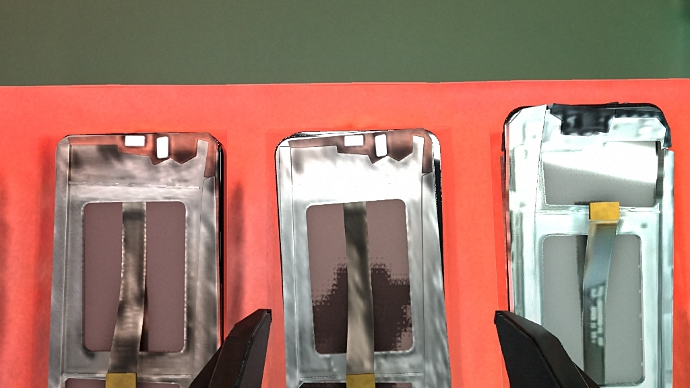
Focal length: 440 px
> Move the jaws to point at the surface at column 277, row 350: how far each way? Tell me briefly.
About 1.8 inches left and 1.9 inches down.
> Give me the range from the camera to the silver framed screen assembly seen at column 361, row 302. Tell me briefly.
Depth: 7.8 inches.
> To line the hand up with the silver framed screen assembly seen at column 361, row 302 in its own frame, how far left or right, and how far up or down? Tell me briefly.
You'd move 0.2 inches left and 0.7 inches down.
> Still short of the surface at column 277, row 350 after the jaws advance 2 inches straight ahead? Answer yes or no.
No
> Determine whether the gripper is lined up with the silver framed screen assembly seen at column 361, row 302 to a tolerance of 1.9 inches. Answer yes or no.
Yes
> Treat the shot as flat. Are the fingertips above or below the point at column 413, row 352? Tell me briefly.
The fingertips appear above the point at column 413, row 352 in the shot.
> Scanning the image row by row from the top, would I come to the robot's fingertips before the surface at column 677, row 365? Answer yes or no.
Yes.
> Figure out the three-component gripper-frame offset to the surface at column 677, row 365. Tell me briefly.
Move 5.6 inches right, 2.0 inches down and 1.0 inches forward.
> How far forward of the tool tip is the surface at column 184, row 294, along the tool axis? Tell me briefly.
Around 1.3 inches to go.
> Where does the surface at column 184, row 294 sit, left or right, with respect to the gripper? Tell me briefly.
Left!
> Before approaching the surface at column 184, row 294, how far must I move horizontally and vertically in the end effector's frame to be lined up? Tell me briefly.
You'd move 3.4 inches left and 0.7 inches down.
